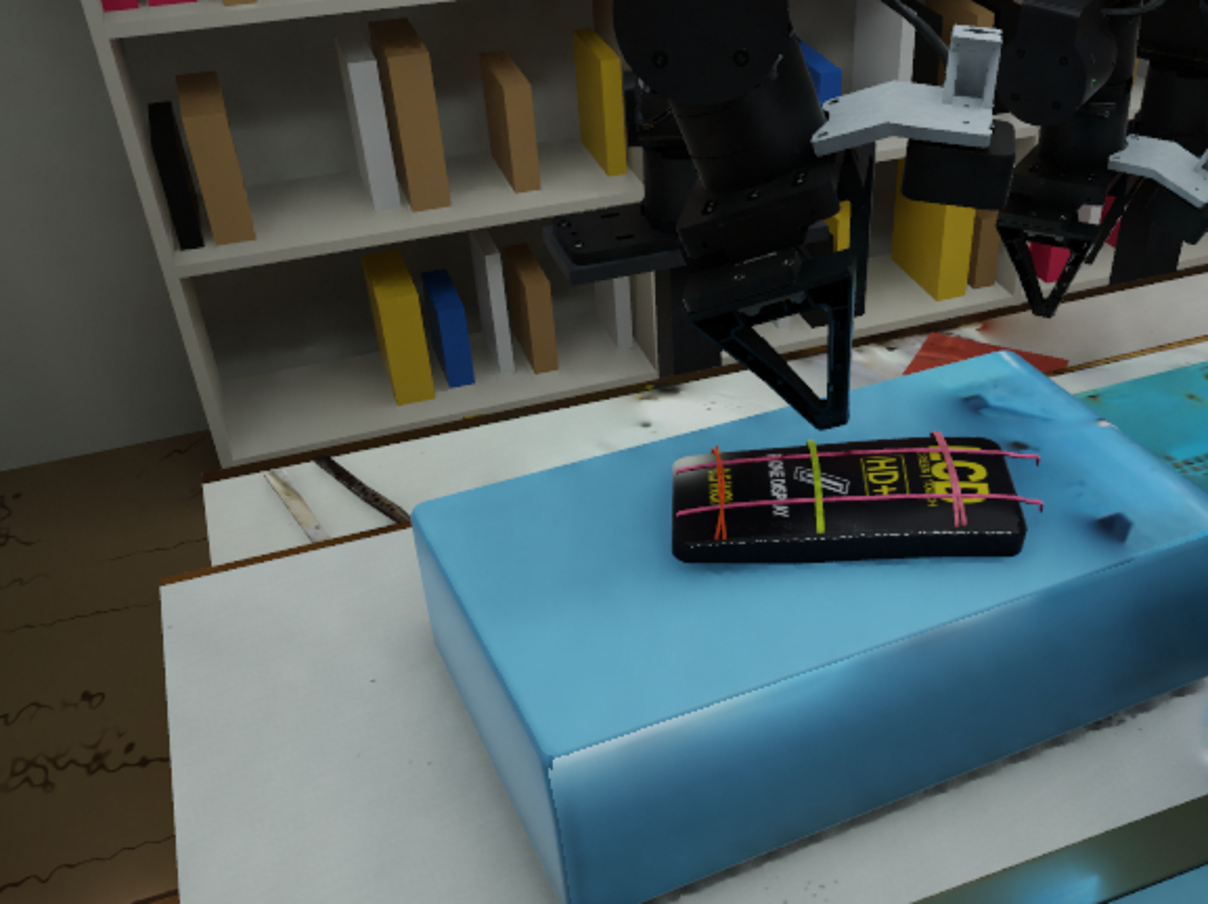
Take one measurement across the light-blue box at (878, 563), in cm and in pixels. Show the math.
Real size ≈ 34.6 cm
Edge pixels: (473, 725), (1153, 454)
Size in pixels = sqrt((1153 - 473)^2 + (725 - 454)^2) = 732 px
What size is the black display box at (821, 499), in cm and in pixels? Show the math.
Real size ≈ 15.7 cm
Edge pixels: (672, 505), (1016, 492)
Size in pixels = sqrt((1016 - 672)^2 + (505 - 492)^2) = 344 px
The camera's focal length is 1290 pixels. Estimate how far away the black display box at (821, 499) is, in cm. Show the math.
Depth = focal length * real size / size in pixels = 1290 * 15.7 / 344 = 58.9 cm
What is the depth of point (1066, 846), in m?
0.558
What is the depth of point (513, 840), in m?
0.563
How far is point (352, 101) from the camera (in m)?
1.850
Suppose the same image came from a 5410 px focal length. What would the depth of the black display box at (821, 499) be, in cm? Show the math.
Depth = focal length * real size / size in pixels = 5410 * 15.7 / 344 = 246.9 cm
